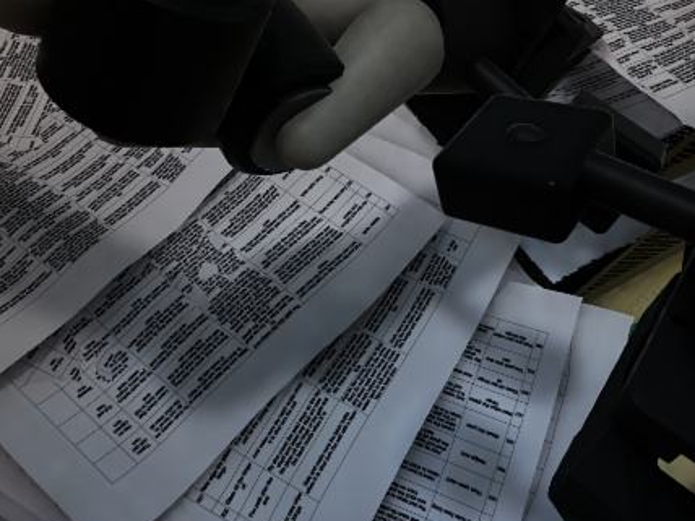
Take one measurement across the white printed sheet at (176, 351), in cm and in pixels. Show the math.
True size ≈ 26.9 cm
Edge pixels: (36, 481), (374, 170)
Size in the image = sqrt((374 - 36)^2 + (481 - 170)^2) = 459 px
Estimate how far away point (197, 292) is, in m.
0.484
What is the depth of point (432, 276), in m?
0.516
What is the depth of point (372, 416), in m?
0.456
